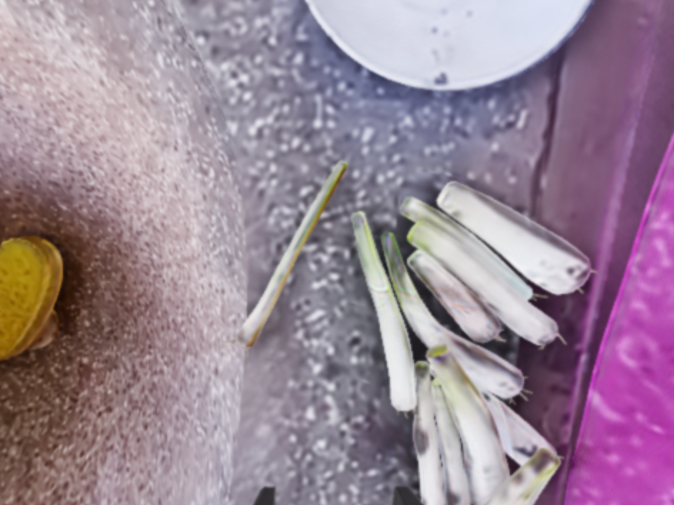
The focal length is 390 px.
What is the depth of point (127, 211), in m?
0.313
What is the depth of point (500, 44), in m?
0.138
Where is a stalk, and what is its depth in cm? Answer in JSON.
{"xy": [254, 325], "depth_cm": 14.2}
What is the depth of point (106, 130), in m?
0.264
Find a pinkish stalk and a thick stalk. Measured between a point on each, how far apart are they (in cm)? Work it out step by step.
Pinkish stalk: pixel (460, 310), depth ≈ 13.9 cm
Thick stalk: pixel (539, 260), depth ≈ 13.4 cm
Difference in the image plane ≈ 3.0 cm
Depth difference = 13.9 − 13.4 = 0.5 cm
Distance = √(difference in the image plane² + depth difference²) = √(3.0² + 0.5²) = 3.0 cm
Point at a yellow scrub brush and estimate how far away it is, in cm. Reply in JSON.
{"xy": [3, 298], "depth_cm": 34.6}
